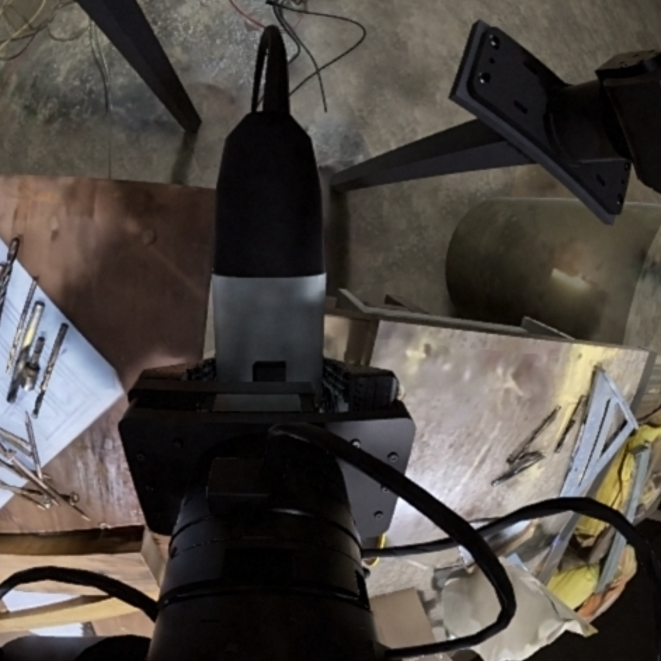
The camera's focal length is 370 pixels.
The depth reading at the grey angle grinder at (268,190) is 15.3 centimeters.
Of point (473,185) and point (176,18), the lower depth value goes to point (176,18).
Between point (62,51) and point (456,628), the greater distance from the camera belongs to point (62,51).
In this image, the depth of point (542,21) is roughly 97.8 centimeters.
